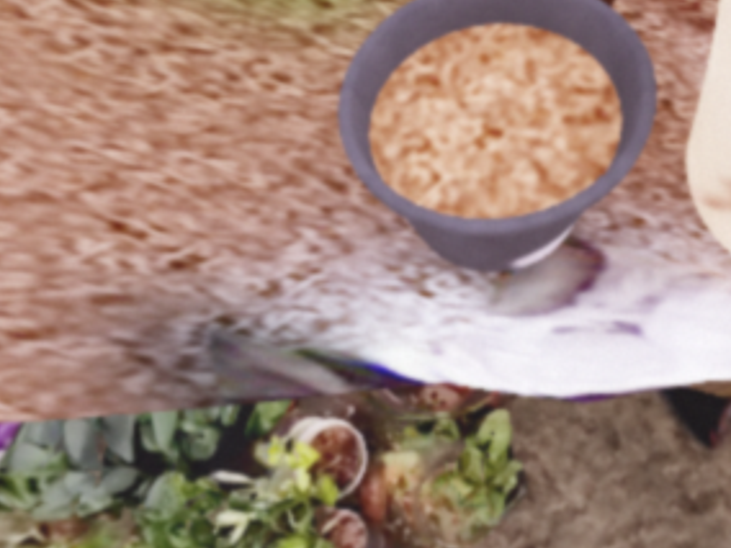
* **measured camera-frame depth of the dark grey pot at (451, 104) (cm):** 23.4
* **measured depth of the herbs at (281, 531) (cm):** 88.9
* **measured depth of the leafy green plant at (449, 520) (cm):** 92.1
